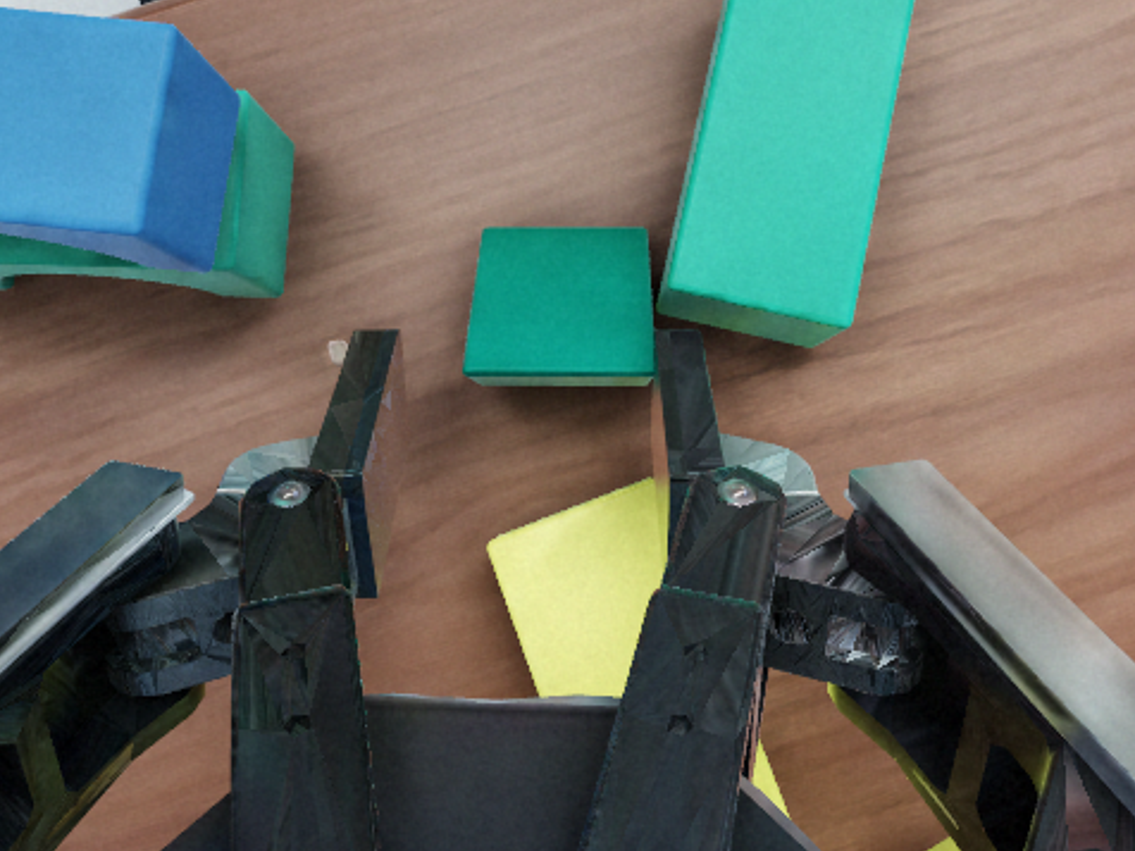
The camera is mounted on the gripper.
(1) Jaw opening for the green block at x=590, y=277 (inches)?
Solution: Around 1.1 in across.
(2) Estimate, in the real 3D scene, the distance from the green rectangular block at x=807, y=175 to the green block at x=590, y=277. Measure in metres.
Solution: It's about 0.040 m.
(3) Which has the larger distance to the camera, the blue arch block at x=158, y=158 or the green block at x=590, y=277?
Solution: My answer is the green block.
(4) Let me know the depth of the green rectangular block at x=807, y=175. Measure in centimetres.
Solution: Approximately 17.8 cm.
